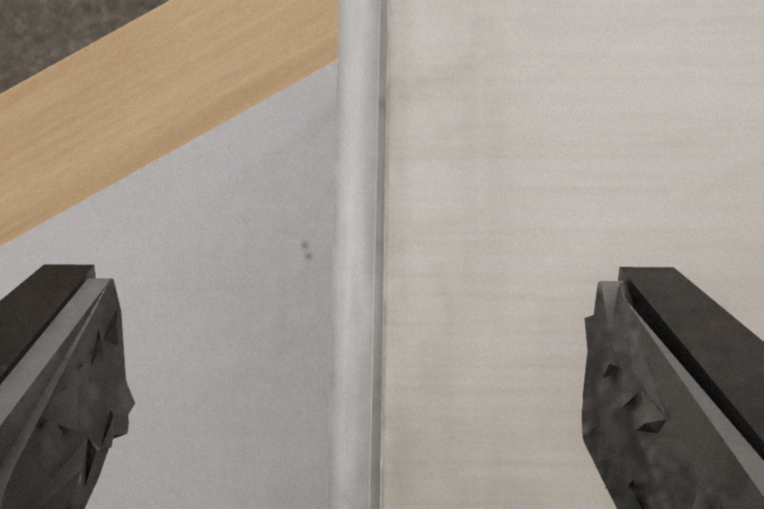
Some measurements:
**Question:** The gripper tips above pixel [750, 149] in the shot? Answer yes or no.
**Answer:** no

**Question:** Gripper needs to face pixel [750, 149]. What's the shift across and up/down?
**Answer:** 6.4 cm right, then 0.2 cm up

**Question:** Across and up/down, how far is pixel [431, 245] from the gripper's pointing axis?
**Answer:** 1.3 cm right, then 1.3 cm down

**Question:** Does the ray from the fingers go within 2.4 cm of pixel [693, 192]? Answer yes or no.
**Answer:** no

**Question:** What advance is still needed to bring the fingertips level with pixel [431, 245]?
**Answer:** 6.7 cm

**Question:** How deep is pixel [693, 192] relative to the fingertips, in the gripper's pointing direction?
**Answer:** 7.0 cm

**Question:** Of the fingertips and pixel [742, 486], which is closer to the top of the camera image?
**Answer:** the fingertips

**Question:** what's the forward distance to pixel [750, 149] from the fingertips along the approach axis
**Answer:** 7.3 cm

